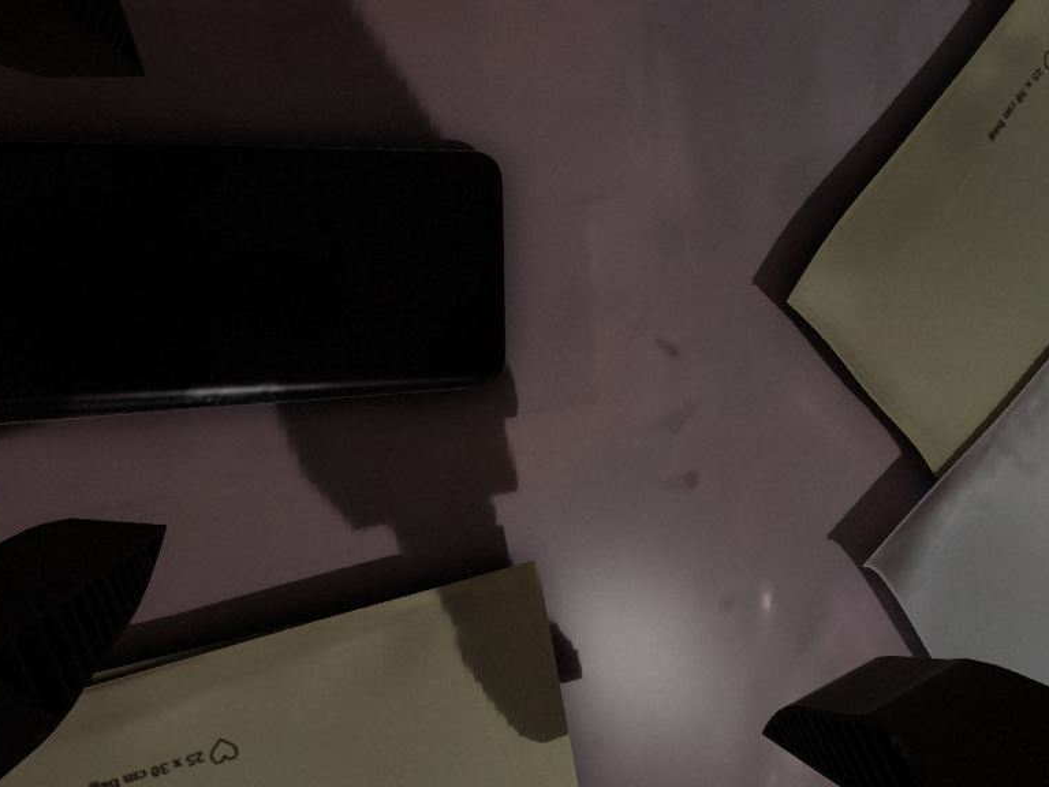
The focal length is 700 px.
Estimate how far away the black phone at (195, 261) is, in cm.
20.9
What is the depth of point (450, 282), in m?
0.231
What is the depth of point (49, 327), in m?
0.206
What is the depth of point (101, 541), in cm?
14.5
